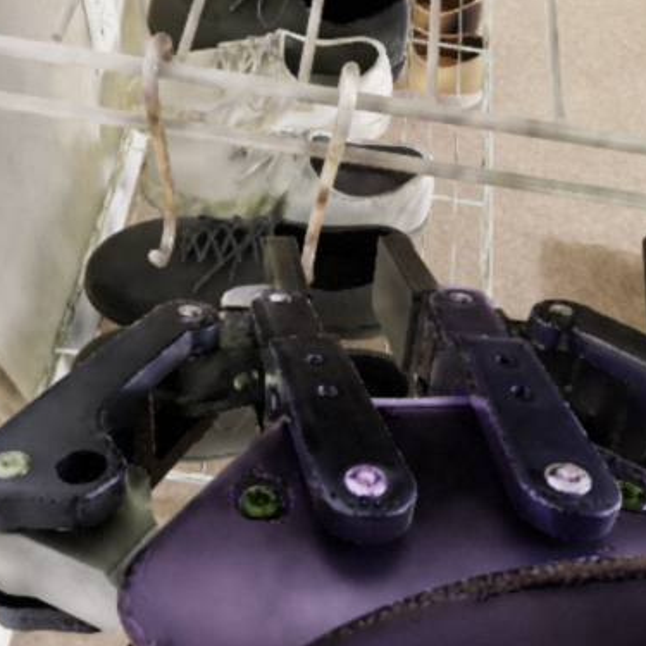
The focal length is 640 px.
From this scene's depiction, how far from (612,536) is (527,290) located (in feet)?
2.601

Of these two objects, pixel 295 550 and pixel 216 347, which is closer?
pixel 295 550

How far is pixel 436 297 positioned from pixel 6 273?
437mm

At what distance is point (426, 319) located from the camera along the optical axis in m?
0.139

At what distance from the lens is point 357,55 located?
0.681 m

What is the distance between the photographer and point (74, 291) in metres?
0.583

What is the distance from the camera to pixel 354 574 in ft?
0.243

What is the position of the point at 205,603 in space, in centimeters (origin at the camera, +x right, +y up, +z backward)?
(-1.3, -3.1, -6.8)

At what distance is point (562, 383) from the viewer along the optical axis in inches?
5.26

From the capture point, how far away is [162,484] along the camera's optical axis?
2.171 feet

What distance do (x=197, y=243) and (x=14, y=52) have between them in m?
0.374

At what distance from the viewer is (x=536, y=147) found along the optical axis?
0.955 metres

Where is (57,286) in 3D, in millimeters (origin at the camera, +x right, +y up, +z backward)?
(-263, 36, -605)

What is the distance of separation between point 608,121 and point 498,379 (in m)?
1.027

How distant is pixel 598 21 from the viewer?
3.611ft

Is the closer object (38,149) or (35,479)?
(35,479)

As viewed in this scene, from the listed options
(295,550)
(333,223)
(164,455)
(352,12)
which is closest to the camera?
(295,550)
